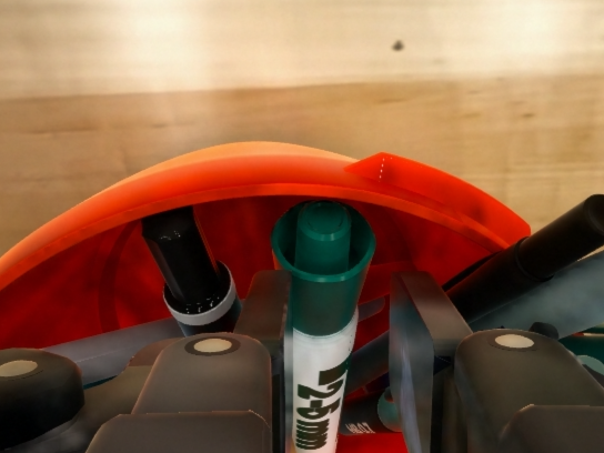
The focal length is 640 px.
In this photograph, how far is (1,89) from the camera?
0.163m

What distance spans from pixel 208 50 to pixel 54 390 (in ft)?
0.399

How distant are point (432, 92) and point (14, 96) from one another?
110 millimetres

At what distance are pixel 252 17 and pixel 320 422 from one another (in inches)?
4.10

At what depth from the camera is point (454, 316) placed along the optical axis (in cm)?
8.4

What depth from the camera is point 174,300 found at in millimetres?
107

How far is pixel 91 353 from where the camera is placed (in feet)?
0.375

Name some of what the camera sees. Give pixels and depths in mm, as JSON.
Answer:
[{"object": "black pen", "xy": [482, 282], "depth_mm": 100}]

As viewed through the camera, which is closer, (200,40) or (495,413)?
(495,413)

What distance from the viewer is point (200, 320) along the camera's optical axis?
0.107 metres

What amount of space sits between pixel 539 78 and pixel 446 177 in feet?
0.291

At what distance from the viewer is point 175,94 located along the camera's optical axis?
0.168 metres

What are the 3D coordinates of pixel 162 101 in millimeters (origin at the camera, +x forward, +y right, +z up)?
(169, -37, 33)

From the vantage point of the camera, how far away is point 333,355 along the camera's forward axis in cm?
13.3

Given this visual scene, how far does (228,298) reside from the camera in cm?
10.8

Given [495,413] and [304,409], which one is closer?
[495,413]

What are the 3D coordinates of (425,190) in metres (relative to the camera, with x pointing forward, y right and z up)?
(0.104, 0.020, 0.006)

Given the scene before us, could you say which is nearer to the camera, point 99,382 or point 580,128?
point 99,382
